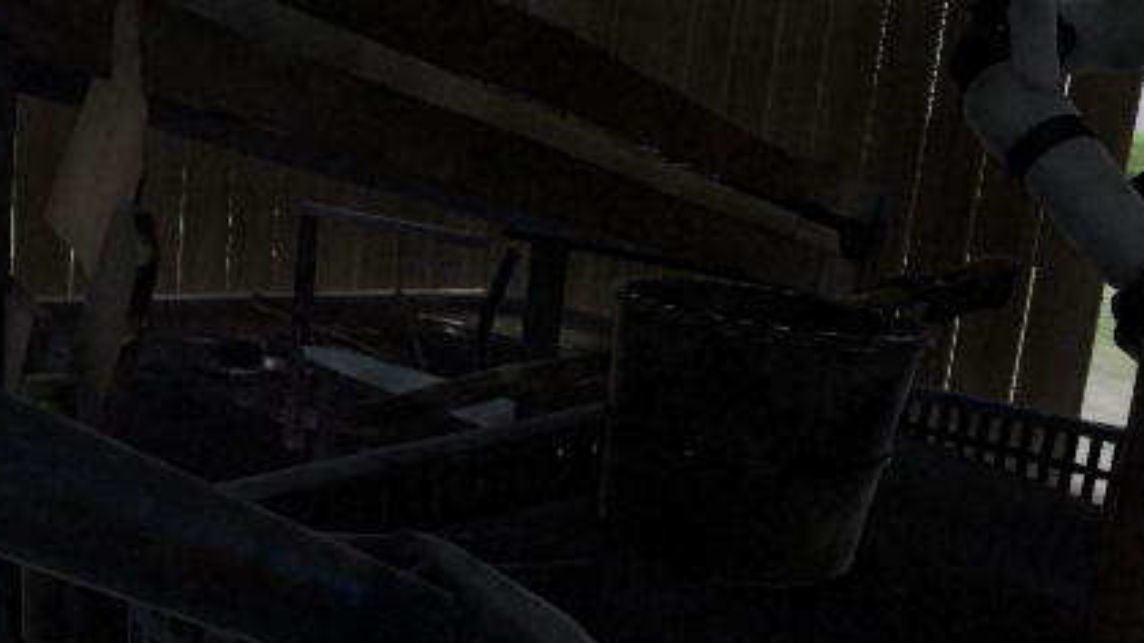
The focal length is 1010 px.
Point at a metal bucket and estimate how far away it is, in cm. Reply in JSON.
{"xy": [761, 377], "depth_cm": 58.9}
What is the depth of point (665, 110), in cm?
86.6
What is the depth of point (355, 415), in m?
0.65
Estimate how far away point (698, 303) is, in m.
0.76
